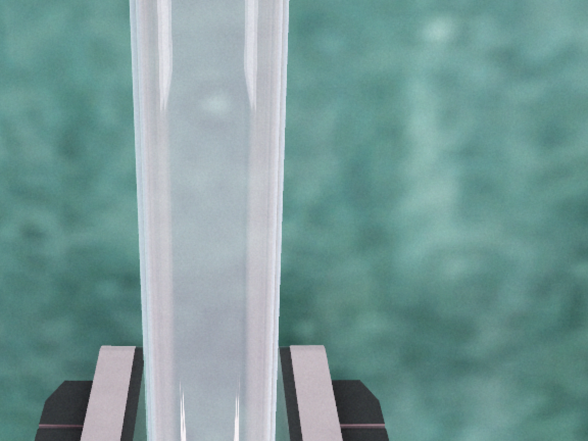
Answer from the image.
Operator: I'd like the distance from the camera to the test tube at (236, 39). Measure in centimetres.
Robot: Approximately 11.7 cm
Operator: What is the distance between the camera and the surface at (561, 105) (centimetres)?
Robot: Approximately 16.4 cm
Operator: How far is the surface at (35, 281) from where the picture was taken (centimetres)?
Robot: Approximately 17.2 cm
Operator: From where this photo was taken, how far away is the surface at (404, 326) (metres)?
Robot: Approximately 0.180 m
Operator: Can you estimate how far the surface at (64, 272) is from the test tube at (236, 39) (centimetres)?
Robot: Approximately 7.0 cm
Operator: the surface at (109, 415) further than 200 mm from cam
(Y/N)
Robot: N
